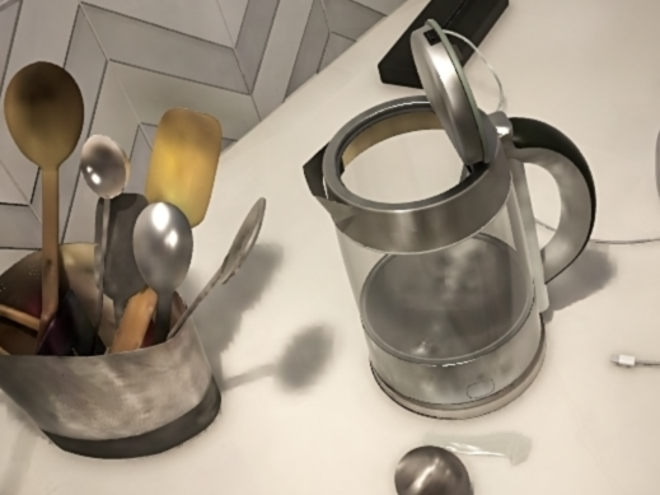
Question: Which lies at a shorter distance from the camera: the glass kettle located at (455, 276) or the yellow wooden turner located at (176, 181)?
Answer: the glass kettle

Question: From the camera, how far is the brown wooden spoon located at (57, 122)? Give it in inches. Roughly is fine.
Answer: 27in

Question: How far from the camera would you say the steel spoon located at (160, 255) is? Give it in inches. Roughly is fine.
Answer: 27in

